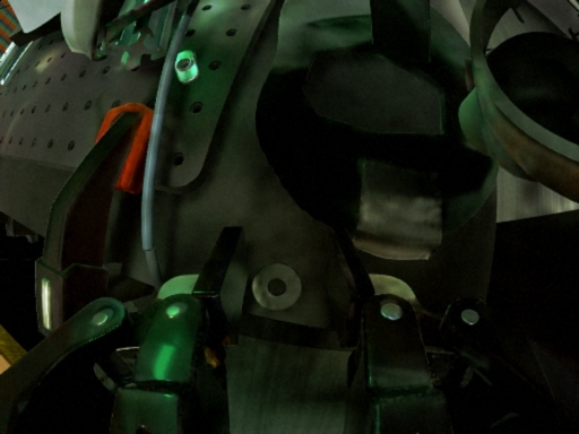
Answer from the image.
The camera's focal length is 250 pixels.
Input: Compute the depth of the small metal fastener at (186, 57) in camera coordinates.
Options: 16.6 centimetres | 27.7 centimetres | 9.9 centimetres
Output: 9.9 centimetres
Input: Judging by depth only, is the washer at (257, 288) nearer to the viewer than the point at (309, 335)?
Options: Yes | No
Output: Yes
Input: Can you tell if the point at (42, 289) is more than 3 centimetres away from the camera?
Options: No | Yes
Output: Yes
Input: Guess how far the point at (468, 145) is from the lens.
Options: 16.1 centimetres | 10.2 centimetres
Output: 10.2 centimetres
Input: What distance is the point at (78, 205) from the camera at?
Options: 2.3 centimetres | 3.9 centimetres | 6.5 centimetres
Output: 6.5 centimetres
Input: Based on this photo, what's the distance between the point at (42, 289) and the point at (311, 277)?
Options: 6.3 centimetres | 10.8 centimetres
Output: 10.8 centimetres
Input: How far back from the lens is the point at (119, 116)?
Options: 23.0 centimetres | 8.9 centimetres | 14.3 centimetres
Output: 8.9 centimetres
